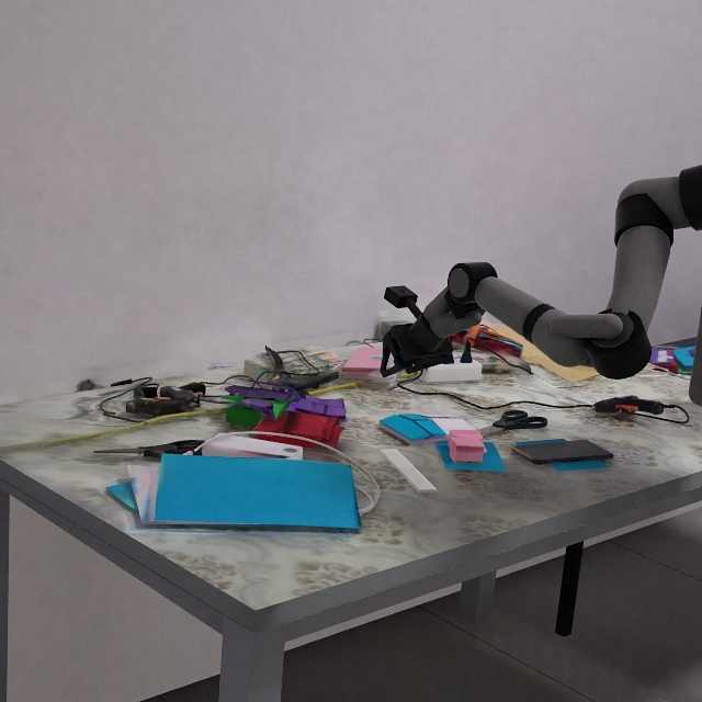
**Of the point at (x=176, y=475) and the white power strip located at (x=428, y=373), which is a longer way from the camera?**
the white power strip located at (x=428, y=373)

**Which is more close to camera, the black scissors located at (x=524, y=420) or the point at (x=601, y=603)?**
the black scissors located at (x=524, y=420)

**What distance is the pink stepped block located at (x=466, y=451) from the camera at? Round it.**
around 7ft

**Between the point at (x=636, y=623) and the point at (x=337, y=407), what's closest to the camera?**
the point at (x=337, y=407)

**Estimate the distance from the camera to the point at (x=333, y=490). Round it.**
around 7ft

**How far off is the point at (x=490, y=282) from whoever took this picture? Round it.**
around 7ft

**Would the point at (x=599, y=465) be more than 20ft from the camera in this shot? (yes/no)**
no

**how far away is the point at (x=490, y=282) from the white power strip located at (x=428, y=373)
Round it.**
around 2ft

